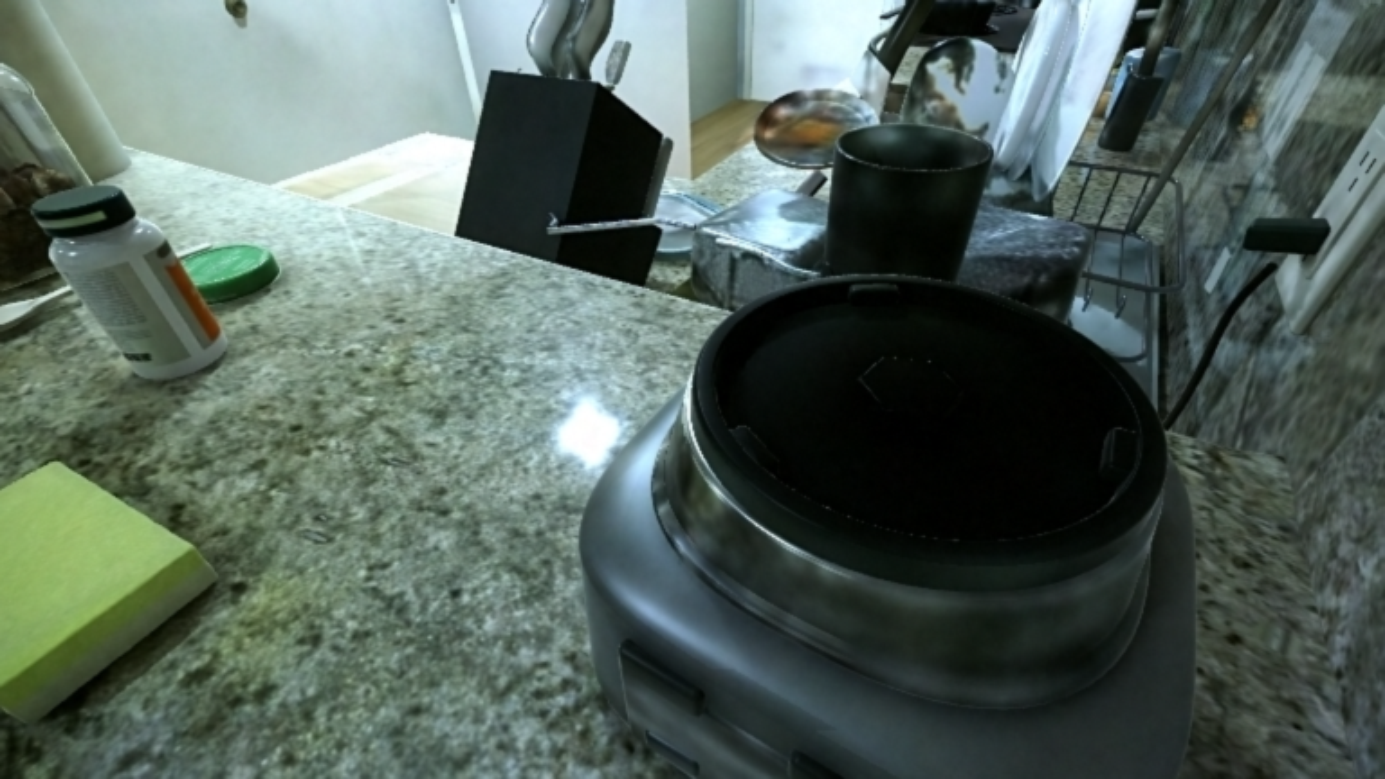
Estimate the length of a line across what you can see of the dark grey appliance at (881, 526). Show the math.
Physical size ≈ 17.0 cm
Edge pixels: (579, 526), (1193, 526)
Size in pixels = 1193 - 579 = 614 px
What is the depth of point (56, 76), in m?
0.61
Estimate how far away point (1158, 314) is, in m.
0.60
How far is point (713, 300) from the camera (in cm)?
59.6
